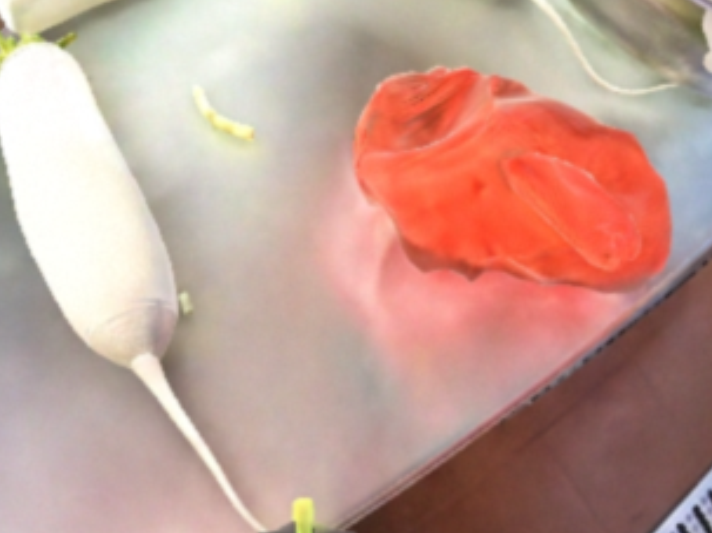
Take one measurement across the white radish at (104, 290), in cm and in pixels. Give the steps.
Physical span ≈ 5.7 cm
Edges: (61, 309), (171, 263)
Span in pixels = √((171 − 61)² + (309 − 263)²) = 119 px
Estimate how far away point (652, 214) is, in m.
0.254
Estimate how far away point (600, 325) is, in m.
0.322
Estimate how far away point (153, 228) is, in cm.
29.6
